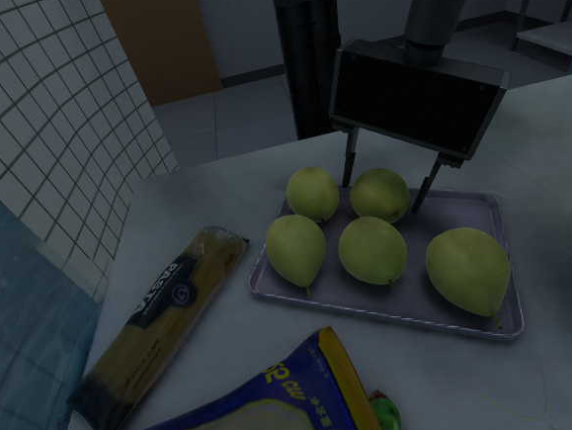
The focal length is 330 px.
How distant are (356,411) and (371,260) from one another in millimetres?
139

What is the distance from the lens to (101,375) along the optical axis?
34.5 cm

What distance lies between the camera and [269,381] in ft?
0.956

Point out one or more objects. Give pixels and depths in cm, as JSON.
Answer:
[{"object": "yellow pasta package", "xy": [121, 365], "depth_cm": 34.7}, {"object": "pear", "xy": [299, 235], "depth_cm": 37.8}, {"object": "green wrapped lollipop", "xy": [388, 423], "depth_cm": 27.9}]

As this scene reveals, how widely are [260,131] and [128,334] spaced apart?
2.031 meters

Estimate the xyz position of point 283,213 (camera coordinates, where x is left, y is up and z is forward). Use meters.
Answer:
(0.005, 0.003, 0.506)

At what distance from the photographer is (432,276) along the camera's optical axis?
0.345 metres

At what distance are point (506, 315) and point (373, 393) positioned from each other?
165mm

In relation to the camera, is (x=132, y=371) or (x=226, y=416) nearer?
(x=226, y=416)

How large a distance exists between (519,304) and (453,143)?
0.176 meters

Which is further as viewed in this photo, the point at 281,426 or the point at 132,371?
the point at 132,371

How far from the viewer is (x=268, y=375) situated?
29.6 centimetres

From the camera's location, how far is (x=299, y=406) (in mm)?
279

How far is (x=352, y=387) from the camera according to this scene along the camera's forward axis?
288 mm

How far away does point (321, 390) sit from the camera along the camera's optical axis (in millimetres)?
284

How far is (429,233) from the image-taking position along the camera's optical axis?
1.431 feet

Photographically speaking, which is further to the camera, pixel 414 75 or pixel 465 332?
pixel 465 332

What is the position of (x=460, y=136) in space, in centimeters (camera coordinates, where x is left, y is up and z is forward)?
(-17.3, 7.7, 32.2)
